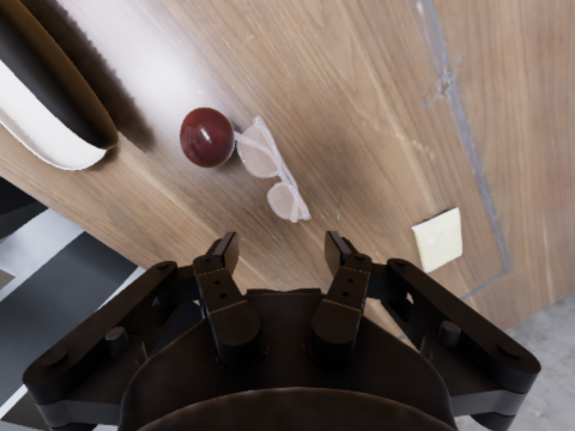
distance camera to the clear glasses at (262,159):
244 millimeters
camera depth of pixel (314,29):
224 millimeters
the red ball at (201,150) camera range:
204 millimeters
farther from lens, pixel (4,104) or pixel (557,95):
Pixel (557,95)
